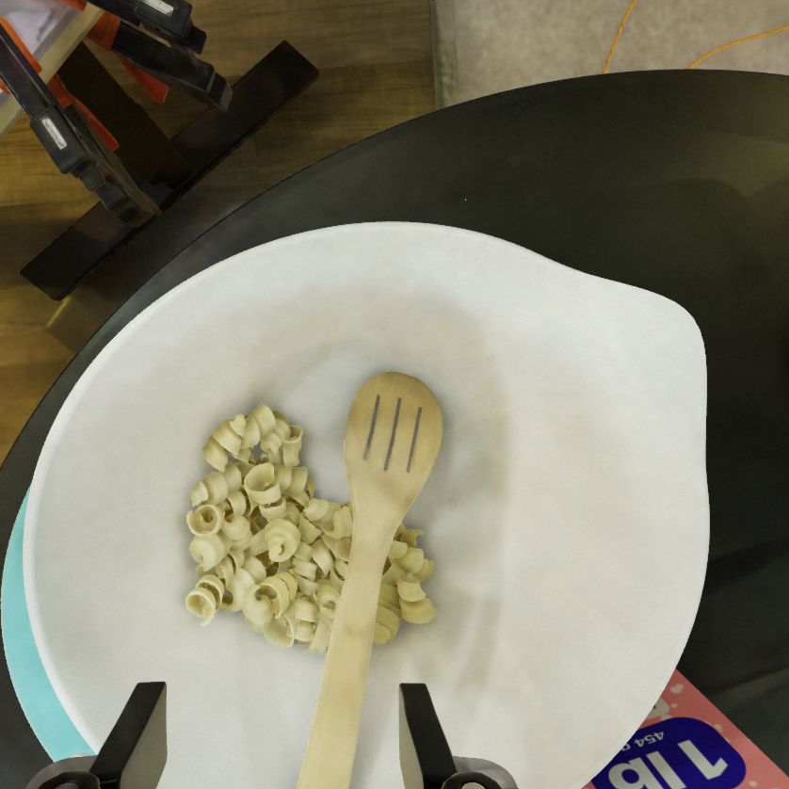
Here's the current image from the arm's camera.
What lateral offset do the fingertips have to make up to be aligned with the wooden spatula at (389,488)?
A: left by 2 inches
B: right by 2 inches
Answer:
B
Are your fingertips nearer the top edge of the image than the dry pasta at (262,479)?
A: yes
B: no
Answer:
B
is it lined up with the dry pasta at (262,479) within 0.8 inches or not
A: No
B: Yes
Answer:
A
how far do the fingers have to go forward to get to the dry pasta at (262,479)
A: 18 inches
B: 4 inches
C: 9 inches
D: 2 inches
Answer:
C
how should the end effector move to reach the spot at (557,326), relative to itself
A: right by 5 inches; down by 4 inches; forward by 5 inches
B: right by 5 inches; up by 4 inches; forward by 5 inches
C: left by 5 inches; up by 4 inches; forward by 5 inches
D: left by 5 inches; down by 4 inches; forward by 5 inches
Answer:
B
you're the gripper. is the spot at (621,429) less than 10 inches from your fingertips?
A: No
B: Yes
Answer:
B
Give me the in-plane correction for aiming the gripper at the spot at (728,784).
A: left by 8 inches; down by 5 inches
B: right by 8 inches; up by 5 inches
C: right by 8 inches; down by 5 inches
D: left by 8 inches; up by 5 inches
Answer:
C
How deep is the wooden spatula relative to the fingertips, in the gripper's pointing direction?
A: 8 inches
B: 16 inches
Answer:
A
